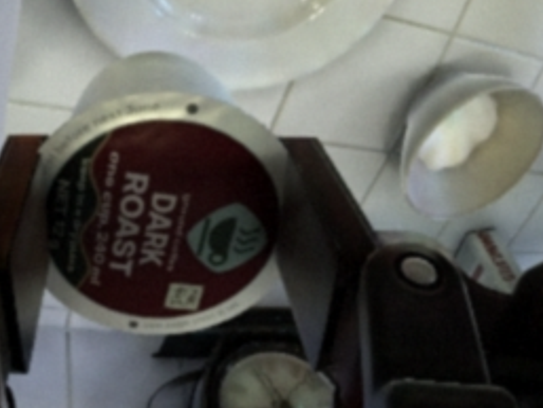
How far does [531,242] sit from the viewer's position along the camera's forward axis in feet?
2.187

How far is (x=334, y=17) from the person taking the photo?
37.2 cm

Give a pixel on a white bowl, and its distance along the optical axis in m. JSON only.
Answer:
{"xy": [442, 153], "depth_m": 0.483}

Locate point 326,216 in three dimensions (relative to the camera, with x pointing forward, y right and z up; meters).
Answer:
(0.085, 0.008, -0.002)

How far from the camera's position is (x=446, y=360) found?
0.195ft

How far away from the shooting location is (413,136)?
422mm

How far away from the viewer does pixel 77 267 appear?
10.4 cm

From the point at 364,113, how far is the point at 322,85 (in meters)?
0.048

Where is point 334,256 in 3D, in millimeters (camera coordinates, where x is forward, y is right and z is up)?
(79, 8, -7)

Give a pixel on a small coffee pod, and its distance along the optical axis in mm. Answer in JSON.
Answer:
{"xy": [176, 174], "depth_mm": 98}

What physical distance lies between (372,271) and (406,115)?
422mm

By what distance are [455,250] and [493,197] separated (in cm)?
15.5

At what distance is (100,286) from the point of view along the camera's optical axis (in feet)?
0.353

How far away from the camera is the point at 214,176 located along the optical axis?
0.100 m

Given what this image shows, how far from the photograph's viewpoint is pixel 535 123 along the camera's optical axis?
1.480ft
